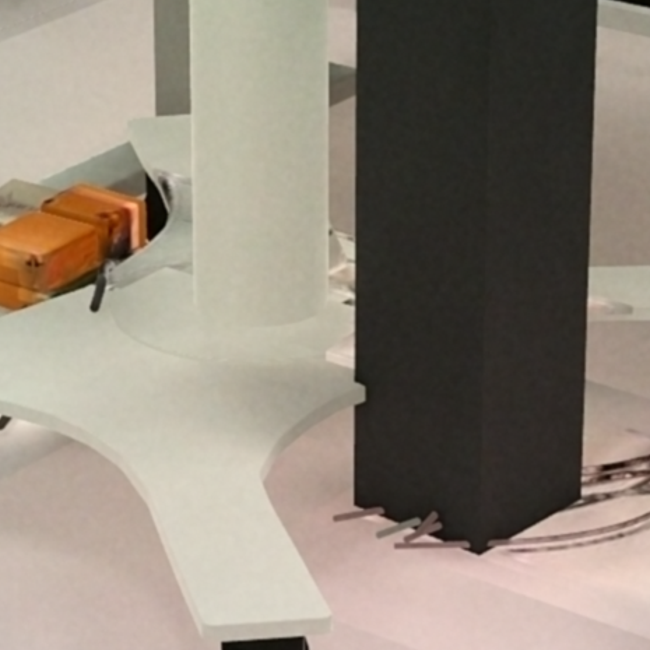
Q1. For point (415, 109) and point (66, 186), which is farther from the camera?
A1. Point (66, 186)

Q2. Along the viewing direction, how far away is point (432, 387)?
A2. 3.00 meters

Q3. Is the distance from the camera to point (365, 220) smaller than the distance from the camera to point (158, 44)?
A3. Yep

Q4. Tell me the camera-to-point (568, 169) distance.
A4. 2.96 meters

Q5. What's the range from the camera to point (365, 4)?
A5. 2.91 meters

